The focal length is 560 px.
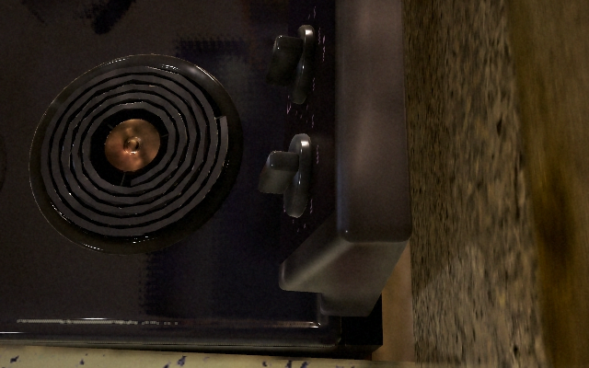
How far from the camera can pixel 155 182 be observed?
1.790 ft

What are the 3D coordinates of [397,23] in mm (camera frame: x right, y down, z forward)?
(49, -77, 269)

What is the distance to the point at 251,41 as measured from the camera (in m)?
0.608

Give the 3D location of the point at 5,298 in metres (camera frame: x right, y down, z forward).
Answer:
(-0.273, 0.109, 0.530)

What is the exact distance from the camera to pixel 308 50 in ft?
1.062

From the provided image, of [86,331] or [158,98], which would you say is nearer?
[86,331]

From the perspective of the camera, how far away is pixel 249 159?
562 millimetres

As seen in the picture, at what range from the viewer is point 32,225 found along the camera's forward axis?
0.553 metres

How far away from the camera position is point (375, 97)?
256 mm

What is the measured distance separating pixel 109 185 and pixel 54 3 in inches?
9.80

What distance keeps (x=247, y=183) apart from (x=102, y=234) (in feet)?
0.477

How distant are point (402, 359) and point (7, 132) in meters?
0.561

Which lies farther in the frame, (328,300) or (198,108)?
(198,108)

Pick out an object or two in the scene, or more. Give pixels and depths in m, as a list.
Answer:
- stove knob (294,66): 0.338 m

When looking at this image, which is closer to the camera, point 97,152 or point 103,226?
point 103,226

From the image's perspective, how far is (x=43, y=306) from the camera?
1.722 feet

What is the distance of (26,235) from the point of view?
1.805ft

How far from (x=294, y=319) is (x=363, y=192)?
0.290 metres
